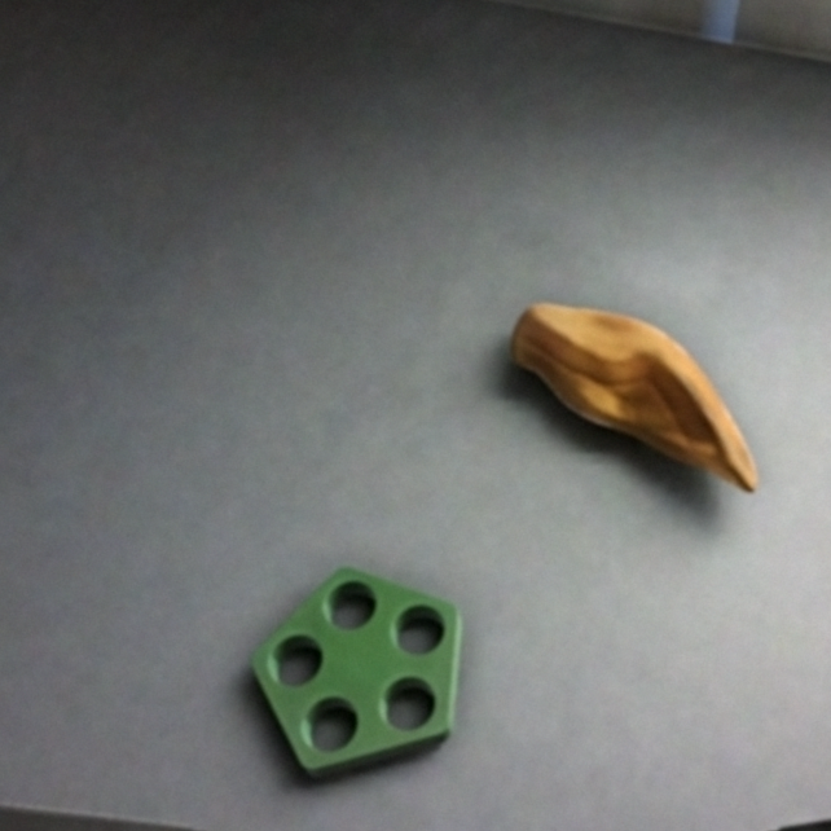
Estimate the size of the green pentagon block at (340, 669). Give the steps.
Physical size ~ 4.9 cm
Edges: (264, 691), (460, 635)
Apparent size = sqrt((460 - 264)**2 + (691 - 635)**2) = 204 px
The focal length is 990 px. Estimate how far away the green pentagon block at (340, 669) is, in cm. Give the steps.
Distance from the camera = focal length * physical size / apparent size = 990 * 4.9 / 204 = 23.8 cm
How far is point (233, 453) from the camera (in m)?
0.281
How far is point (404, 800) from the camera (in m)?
0.232
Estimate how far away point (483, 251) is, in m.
0.319
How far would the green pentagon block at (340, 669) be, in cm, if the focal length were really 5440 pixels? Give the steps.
Distance from the camera = focal length * physical size / apparent size = 5440 * 4.9 / 204 = 130.7 cm
